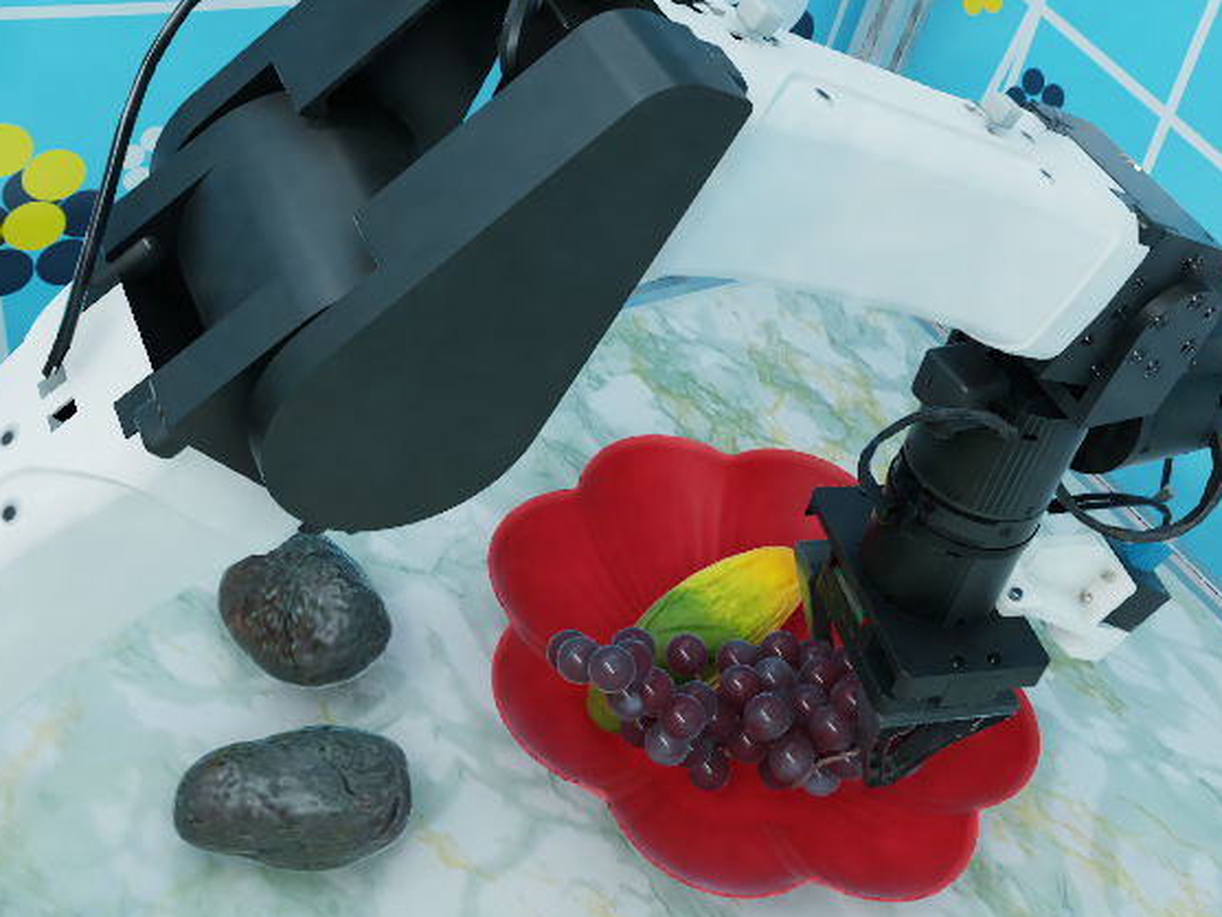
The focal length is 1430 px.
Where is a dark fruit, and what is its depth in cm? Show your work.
Position in the image: (317, 591)
Opposite edges: (239, 648), (372, 581)
Span in pixels = sqrt((372 - 239)^2 + (648 - 581)^2) = 149 px
Physical span ≈ 6.0 cm
Distance = focal length * physical span / span in pixels = 1430 * 6.0 / 149 = 57.6 cm
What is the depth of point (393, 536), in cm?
67.9
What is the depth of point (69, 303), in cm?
29.6
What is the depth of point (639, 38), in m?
0.269
